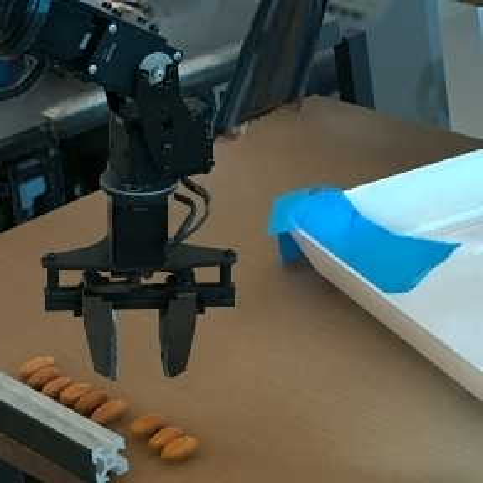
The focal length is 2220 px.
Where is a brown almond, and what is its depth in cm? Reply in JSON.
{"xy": [91, 401], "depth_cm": 120.4}
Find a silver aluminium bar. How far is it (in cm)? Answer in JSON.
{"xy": [4, 398], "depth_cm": 119.7}
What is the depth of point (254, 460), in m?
1.131
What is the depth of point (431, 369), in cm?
118.6
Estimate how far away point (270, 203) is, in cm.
142.4
